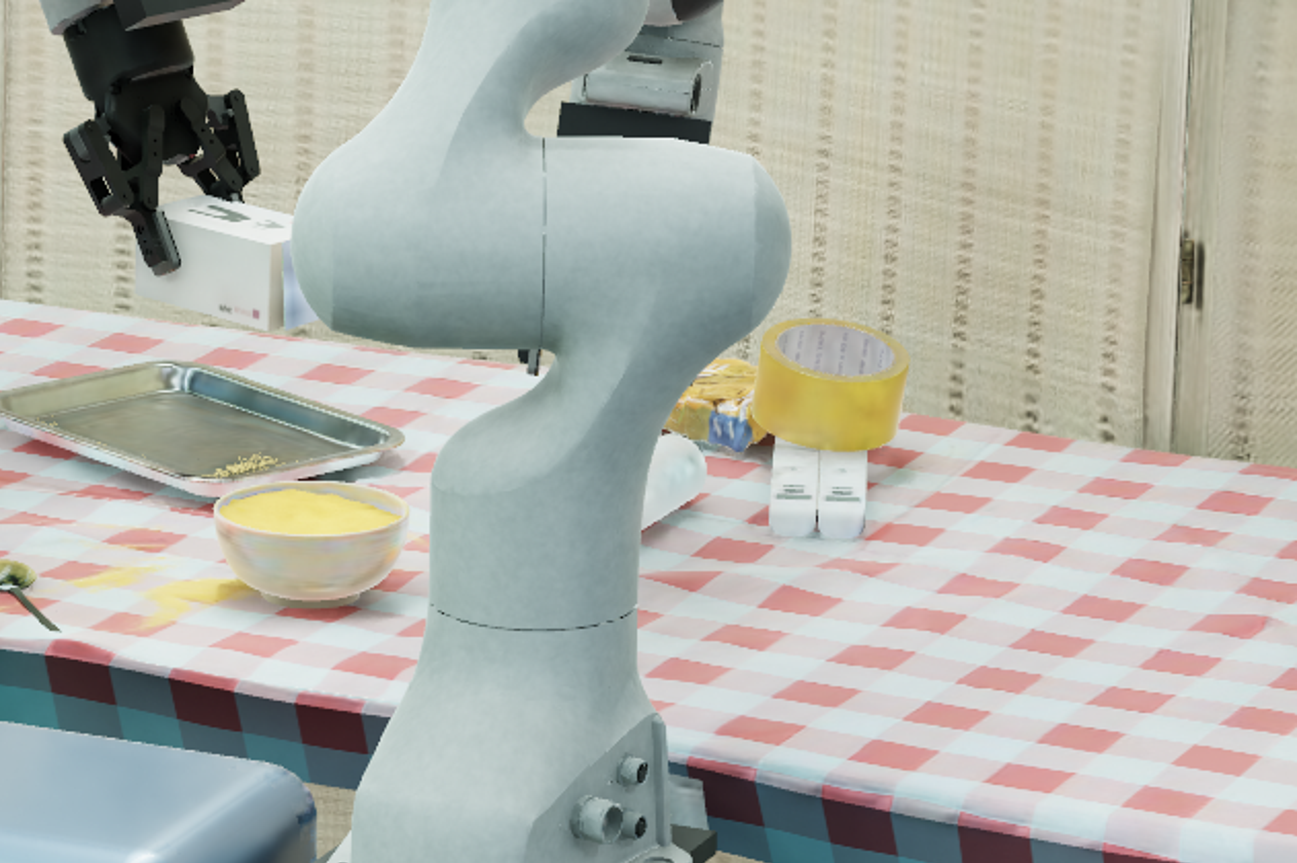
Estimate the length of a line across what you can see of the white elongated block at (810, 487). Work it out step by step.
True span: about 5.8 cm
Endpoints: (771, 485), (865, 490)
Span in pixels = sqrt((865 - 771)^2 + (490 - 485)^2) = 94 px
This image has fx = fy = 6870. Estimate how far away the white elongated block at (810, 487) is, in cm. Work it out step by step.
Distance from the camera = focal length * true span / span in pixels = 6870 * 5.8 / 94 = 423.9 cm
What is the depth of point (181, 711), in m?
3.97
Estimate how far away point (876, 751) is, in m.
3.83
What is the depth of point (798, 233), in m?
4.65
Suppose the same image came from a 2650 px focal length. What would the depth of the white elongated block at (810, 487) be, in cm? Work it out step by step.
Distance from the camera = focal length * true span / span in pixels = 2650 * 5.8 / 94 = 163.5 cm
